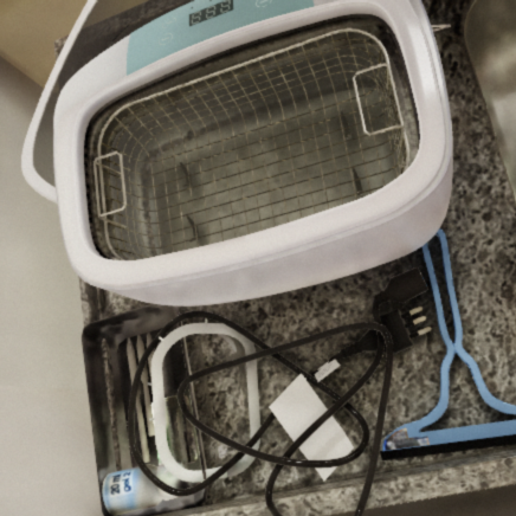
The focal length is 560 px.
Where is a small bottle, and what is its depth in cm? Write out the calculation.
Position in the image: (134, 497)
Edges: (126, 470), (135, 511)
Size in the image = sqrt((135 - 126)^2 + (511 - 470)^2) = 42 px
True size ≈ 3.6 cm
Distance from the camera = focal length * true size / size in the image = 560 * 3.6 / 42 = 48.0 cm
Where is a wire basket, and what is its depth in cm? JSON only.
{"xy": [395, 100], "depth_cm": 36.8}
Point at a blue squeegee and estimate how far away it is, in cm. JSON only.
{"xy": [407, 445], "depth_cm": 46.0}
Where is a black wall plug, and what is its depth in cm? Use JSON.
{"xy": [404, 337], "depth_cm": 46.7}
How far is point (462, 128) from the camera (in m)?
0.505
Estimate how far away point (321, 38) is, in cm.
40.2
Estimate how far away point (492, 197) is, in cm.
48.7
